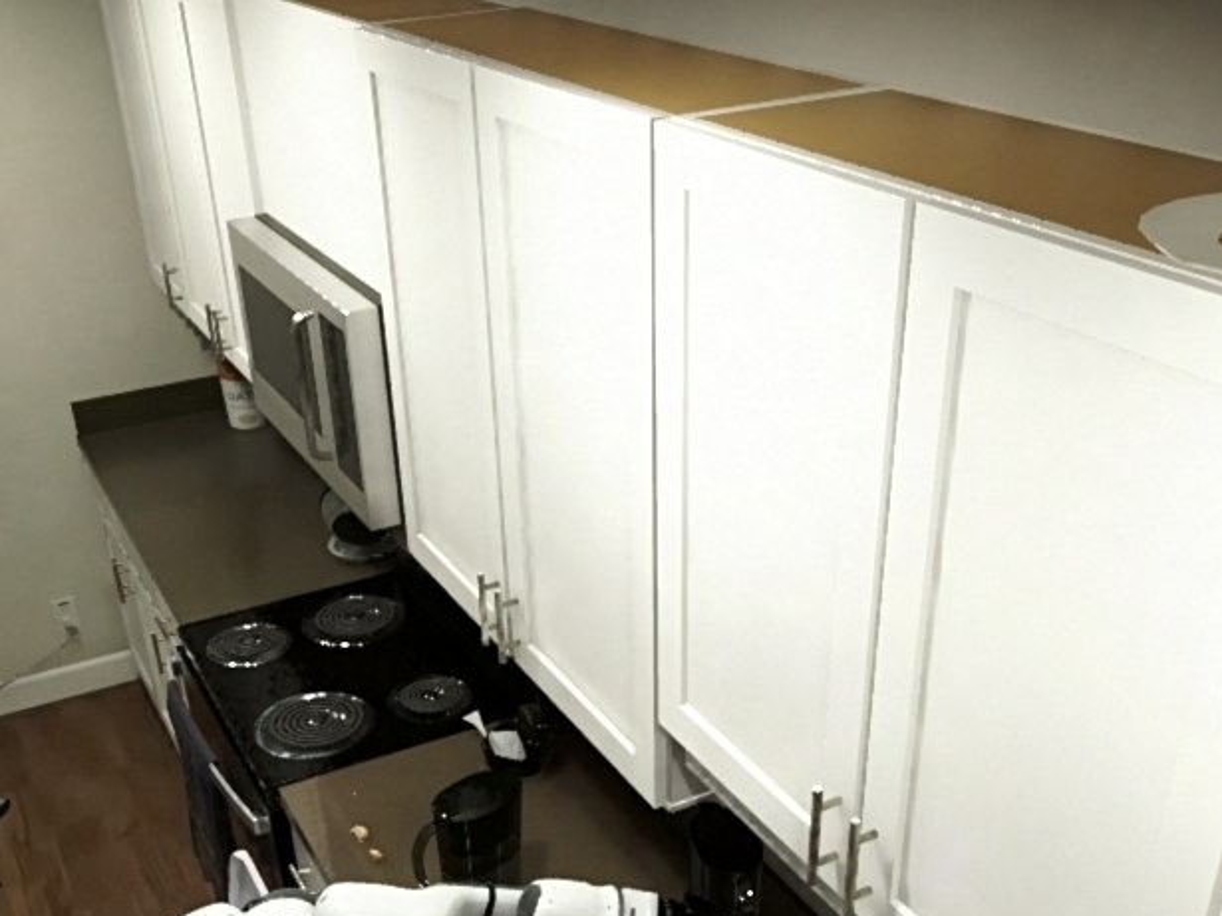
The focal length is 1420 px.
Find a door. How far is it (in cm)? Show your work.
Location: (589, 370)
Edge pixels: (569, 87), (595, 744)
Apparent span = √((595 − 569)² + (744 − 87)²) = 658 px
Actual span ≈ 90.2 cm
Depth = focal length × actual span / apparent span = 1420 × 90.2 / 658 = 194.7 cm
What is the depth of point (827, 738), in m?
1.509
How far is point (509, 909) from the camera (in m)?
2.145
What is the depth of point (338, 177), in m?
2.541
